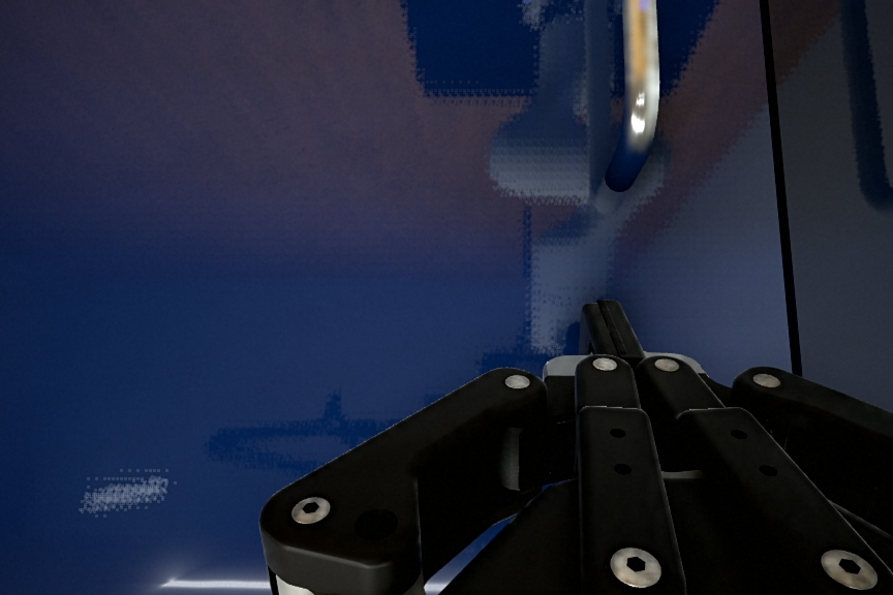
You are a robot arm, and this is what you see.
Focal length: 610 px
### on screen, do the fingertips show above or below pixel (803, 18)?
below

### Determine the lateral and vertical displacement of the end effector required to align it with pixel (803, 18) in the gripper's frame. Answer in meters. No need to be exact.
0.07m to the right and 0.08m up

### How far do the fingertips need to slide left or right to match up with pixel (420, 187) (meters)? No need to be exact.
0.05m to the left

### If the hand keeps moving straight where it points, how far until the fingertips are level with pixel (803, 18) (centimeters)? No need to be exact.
7cm

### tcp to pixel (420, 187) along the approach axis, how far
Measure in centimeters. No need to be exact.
3cm

